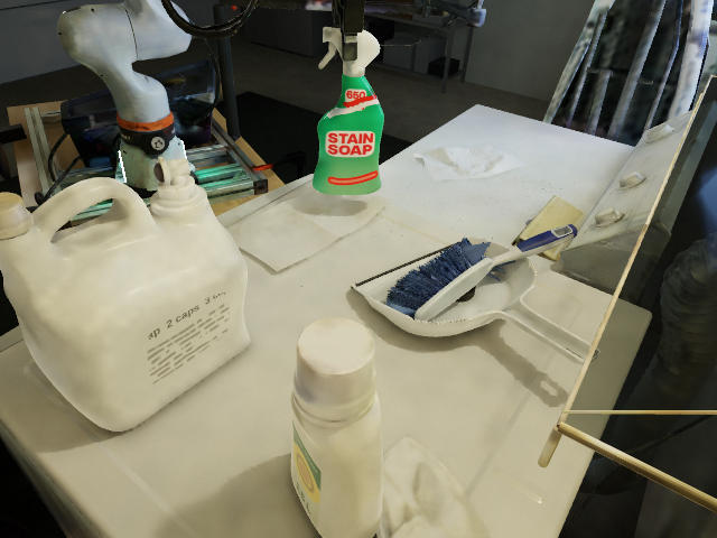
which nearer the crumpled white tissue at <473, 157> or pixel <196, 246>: pixel <196, 246>
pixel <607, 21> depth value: 163.9 centimetres
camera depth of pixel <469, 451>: 56.9 centimetres
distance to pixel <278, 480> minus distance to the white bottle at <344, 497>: 11.2 centimetres
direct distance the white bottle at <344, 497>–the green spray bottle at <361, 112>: 58.0 centimetres
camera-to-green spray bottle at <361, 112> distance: 80.3 centimetres
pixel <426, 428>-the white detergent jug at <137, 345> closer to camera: the white detergent jug at <137, 345>
